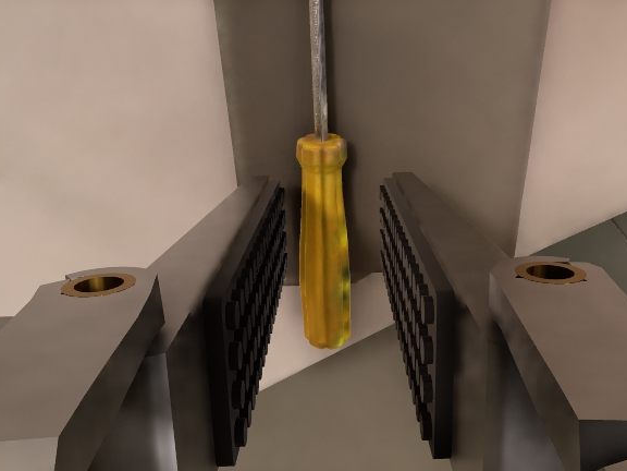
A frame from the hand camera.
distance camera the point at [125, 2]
approx. 136 millimeters
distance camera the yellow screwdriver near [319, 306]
approx. 158 millimeters
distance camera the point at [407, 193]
approx. 112 millimeters
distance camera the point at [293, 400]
approx. 261 millimeters
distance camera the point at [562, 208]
approx. 160 millimeters
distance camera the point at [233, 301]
approx. 69 millimeters
